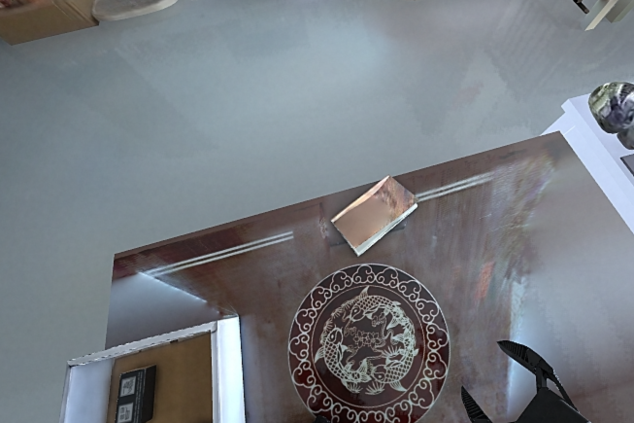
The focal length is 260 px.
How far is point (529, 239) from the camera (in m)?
0.69
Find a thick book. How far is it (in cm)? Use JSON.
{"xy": [383, 196], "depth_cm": 73.3}
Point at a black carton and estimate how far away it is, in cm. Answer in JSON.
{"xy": [129, 409], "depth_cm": 57.7}
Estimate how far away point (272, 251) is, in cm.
73.3
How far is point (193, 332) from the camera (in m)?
0.57
